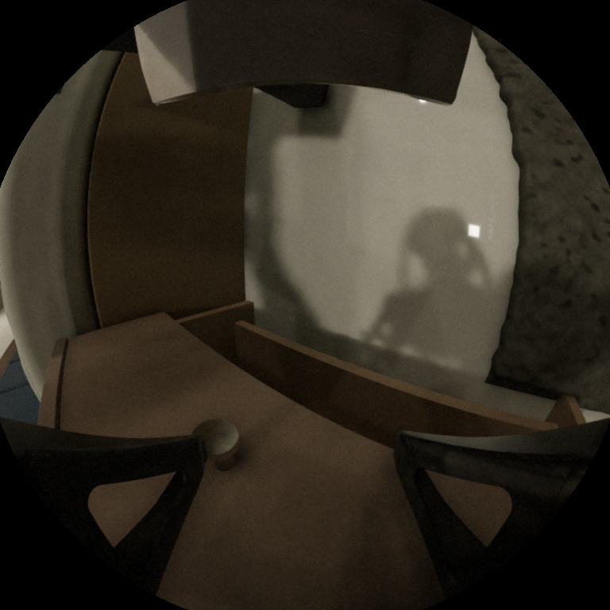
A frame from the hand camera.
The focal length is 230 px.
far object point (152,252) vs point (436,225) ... Point (152,252).
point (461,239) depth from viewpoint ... 188 mm.
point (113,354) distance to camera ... 166 mm.
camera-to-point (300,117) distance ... 262 mm.
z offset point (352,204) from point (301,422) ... 135 mm.
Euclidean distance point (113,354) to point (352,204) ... 320 mm.
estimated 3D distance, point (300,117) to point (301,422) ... 383 mm.
